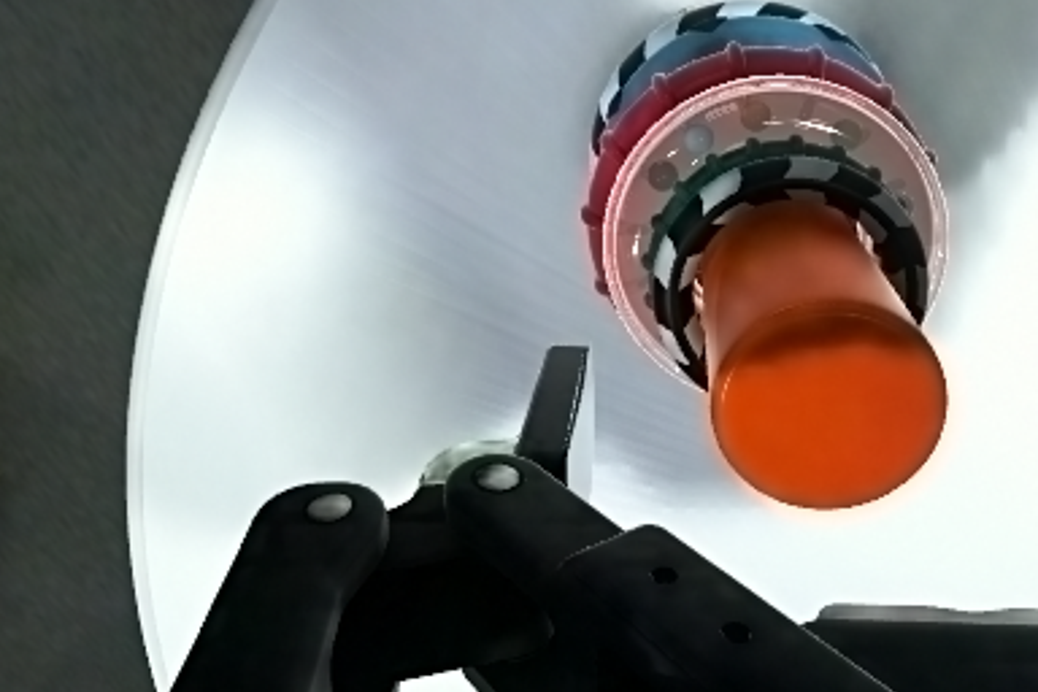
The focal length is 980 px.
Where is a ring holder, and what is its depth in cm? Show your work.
Location: (842, 401)
Opposite edges: (711, 423), (899, 297)
Size in the image = sqrt((899 - 711)^2 + (423 - 297)^2) = 226 px
Physical size ≈ 3.9 cm
Distance = focal length * physical size / size in the image = 980 * 3.9 / 226 = 16.9 cm
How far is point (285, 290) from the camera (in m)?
0.373
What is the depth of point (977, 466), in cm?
38.3
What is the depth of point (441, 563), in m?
0.109
